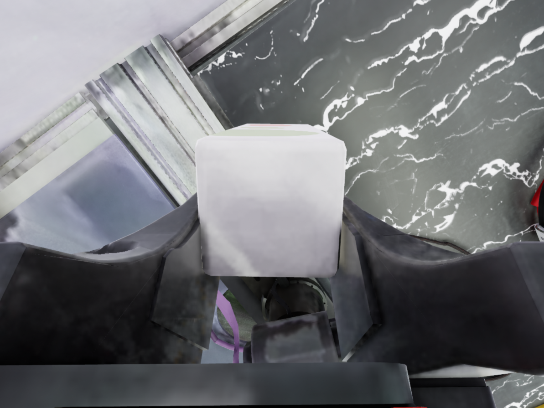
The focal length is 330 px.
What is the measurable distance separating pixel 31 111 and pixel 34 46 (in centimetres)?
12.4

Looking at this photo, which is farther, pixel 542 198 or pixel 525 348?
pixel 542 198

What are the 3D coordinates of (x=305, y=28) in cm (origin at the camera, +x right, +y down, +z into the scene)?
(3.1, -16.1, 30.2)

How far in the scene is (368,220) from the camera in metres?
0.098

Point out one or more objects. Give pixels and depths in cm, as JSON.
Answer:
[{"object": "carton", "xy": [284, 188], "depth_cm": 9.5}]

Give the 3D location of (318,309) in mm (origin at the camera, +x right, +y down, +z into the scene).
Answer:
(48, 107, 333)

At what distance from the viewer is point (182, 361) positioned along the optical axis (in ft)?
0.308

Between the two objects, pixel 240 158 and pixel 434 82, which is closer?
pixel 240 158

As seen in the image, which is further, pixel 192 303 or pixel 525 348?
pixel 192 303

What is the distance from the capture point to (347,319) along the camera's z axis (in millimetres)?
105

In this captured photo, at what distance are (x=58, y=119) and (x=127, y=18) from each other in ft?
0.482

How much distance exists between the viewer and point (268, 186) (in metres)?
0.095

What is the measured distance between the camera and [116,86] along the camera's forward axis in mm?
323

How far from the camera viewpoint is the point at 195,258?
96 mm

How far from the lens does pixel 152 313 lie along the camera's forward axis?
6.7 cm

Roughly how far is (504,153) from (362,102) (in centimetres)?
16.0

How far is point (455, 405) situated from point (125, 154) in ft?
1.130

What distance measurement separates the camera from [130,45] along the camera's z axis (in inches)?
11.70
